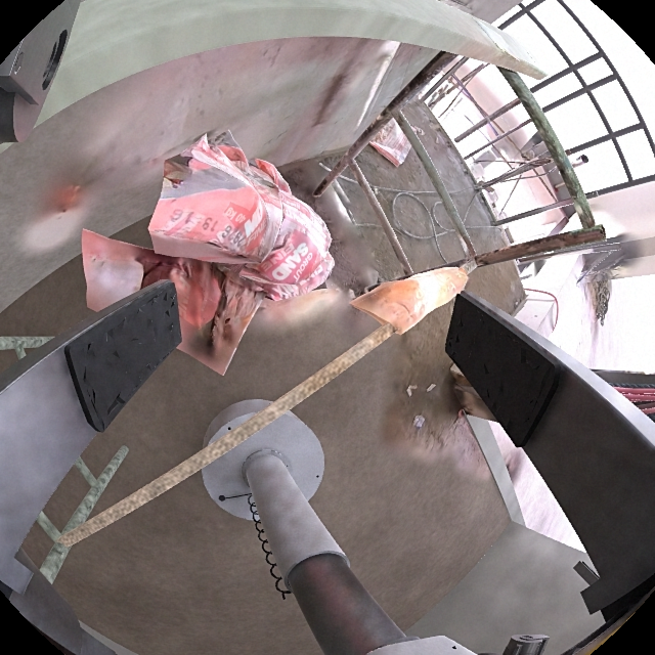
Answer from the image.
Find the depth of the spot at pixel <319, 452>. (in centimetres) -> 113 centimetres from the camera.
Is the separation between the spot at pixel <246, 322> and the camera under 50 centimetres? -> No.
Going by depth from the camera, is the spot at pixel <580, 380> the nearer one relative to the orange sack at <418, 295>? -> Yes.
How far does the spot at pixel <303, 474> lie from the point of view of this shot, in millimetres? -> 1099 millimetres from the camera.
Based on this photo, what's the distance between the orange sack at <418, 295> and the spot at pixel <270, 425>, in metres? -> My estimate is 0.73 metres.
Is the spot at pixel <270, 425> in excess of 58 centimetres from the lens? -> Yes.
